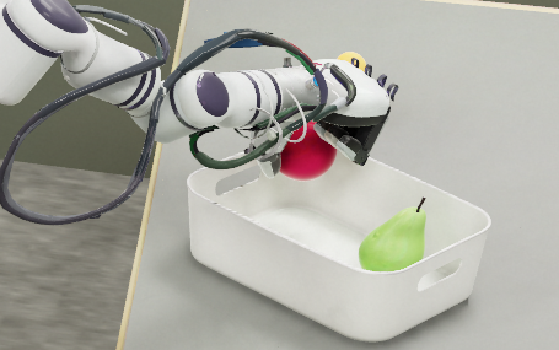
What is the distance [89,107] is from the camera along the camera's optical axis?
4.636m

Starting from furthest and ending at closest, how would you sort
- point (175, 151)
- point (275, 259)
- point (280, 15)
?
point (280, 15)
point (175, 151)
point (275, 259)

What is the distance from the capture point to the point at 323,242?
2.914m

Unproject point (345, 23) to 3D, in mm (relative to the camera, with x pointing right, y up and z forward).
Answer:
(88, 200, 3464)

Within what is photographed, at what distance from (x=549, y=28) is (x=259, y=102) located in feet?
3.127

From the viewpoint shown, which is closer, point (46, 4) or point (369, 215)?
point (46, 4)

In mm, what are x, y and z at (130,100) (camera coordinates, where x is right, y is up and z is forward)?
(-144, 72, 2534)

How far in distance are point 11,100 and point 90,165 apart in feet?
7.276

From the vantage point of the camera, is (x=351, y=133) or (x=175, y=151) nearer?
(x=351, y=133)

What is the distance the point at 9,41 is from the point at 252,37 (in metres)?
0.281

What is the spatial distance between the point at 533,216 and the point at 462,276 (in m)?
0.257

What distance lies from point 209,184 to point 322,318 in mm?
222

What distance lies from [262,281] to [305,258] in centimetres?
8.0

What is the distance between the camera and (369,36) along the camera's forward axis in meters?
3.435

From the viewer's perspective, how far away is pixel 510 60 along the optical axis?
11.186 feet

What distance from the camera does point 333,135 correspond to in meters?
2.798

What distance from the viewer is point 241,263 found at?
279.6 centimetres

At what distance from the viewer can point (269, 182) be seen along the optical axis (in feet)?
9.675

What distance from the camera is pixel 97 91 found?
251.3cm

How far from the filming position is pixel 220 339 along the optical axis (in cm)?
271.2

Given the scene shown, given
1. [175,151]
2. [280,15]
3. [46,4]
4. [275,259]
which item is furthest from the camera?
[280,15]

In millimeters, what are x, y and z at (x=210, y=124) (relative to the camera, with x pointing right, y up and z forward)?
(-68, 50, 2589)

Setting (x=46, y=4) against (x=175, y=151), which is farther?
(x=175, y=151)
